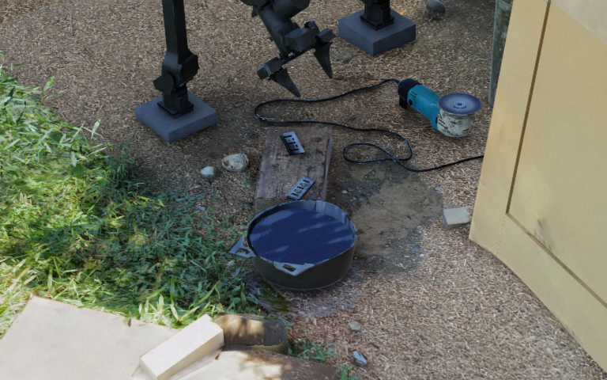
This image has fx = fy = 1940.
**What depth does the camera see the wedge-shaped block at column 458, row 216 at?
(A) 2.04 meters
(B) 4.23 meters**
B

**What depth does the camera see the pale wood block at column 186, row 354 at?
(A) 2.01 meters
(B) 3.72 meters**
B

**What depth does the camera see the teal angle grinder at column 414, row 94 at?
(A) 2.49 meters
(B) 4.58 meters**
B

**What depth does the camera see the black round tub at column 317, row 261 at?
(A) 6.26 meters
(B) 1.72 meters
(C) 4.07 meters
(D) 2.65 meters**
C

**What depth does the camera see the black cord at column 397, row 161 at?
(A) 4.40 meters
(B) 2.27 meters**
A

**What depth does the camera see the brown wooden block at column 292, row 168 at?
(A) 2.11 meters
(B) 4.36 meters
(C) 1.02 meters**
B

**How far from the camera would you say the slotted planer blade at column 296, row 190 is?
(A) 6.77 meters
(B) 10.69 meters
(C) 4.28 meters**
C

**Work out how far the surface at column 574, row 84 is from the camera's viewpoint.
(A) 7.32 meters
(B) 3.78 meters
(C) 14.16 meters**
B

